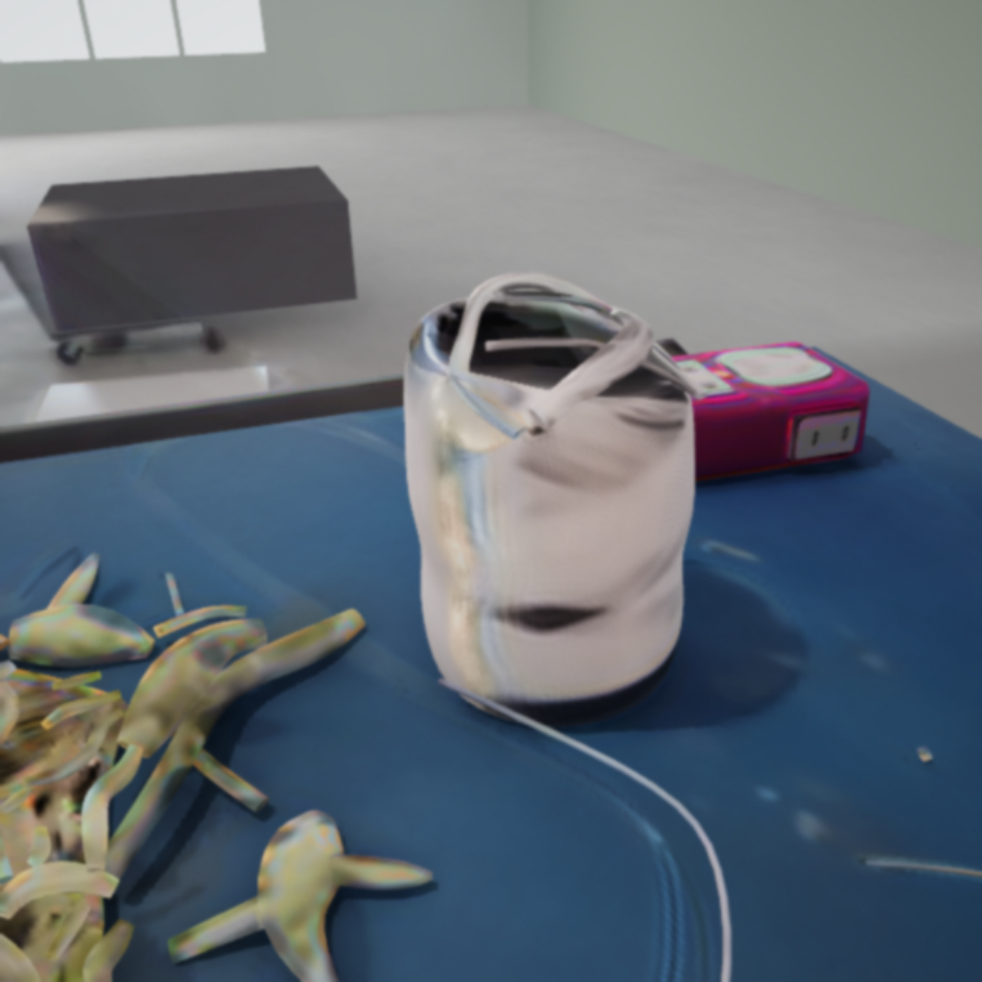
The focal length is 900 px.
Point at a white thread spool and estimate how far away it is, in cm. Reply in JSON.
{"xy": [580, 576], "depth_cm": 20.8}
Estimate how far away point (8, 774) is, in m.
0.21
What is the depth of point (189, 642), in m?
0.24
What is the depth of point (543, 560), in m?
0.21
